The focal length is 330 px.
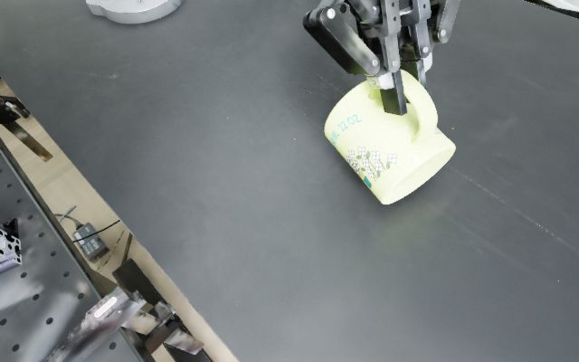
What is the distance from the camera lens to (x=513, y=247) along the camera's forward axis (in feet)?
1.08

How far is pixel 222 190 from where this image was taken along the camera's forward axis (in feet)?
1.25

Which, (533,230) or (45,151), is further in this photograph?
(45,151)

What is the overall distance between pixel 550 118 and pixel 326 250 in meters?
0.34

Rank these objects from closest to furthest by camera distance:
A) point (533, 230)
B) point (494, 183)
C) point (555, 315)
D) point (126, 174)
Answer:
point (555, 315) → point (533, 230) → point (494, 183) → point (126, 174)

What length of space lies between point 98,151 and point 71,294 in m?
0.19

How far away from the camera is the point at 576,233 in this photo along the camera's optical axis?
33.4 centimetres

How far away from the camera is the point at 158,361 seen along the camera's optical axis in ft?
3.19

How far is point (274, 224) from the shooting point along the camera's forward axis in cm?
35.5

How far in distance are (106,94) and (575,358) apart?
611mm

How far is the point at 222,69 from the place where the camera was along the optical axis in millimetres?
501

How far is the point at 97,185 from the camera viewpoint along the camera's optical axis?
1.297ft

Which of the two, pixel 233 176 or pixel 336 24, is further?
pixel 233 176

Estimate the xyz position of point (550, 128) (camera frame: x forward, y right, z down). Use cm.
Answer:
(40.8, 32.2, -6.4)

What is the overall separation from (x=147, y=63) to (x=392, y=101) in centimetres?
41.0

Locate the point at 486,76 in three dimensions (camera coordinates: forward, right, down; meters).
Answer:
(0.464, 0.276, -0.147)

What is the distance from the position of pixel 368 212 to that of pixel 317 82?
21.4 cm

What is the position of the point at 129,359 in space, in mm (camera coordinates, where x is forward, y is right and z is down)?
(275, -133, 148)

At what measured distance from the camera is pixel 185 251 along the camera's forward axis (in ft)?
1.13

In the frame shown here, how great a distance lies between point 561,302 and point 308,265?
0.758ft

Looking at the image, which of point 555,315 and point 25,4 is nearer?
point 555,315

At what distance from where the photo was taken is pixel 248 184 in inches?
15.18

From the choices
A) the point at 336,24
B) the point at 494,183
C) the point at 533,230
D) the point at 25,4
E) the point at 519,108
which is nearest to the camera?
the point at 336,24
